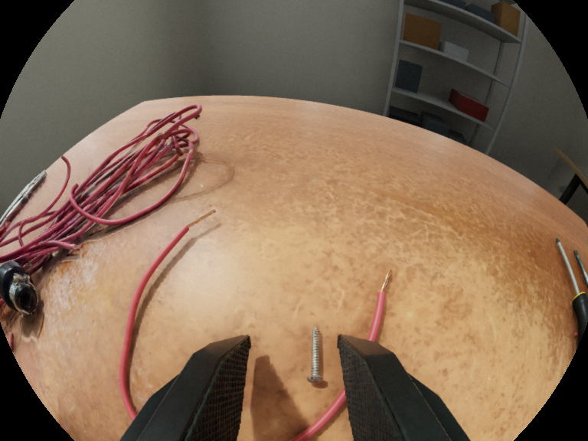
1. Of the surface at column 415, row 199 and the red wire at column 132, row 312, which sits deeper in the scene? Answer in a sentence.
The surface at column 415, row 199 is the more distant one.
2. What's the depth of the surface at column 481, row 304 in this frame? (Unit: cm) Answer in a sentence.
Its depth is about 7.8 cm.
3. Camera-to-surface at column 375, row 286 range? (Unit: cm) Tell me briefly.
Somewhere near 9.0 cm.
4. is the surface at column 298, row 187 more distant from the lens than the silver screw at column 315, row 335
yep
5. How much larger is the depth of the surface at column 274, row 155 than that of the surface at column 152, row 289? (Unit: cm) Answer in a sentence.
It's 7.8 cm farther away.
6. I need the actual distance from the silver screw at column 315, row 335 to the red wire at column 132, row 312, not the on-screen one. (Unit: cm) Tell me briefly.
Around 8.2 cm, point to point.
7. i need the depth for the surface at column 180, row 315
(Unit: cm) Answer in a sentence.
I'd estimate 7.9 cm.
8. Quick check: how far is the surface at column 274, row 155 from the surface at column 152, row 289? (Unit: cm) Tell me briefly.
Approximately 12.8 cm.
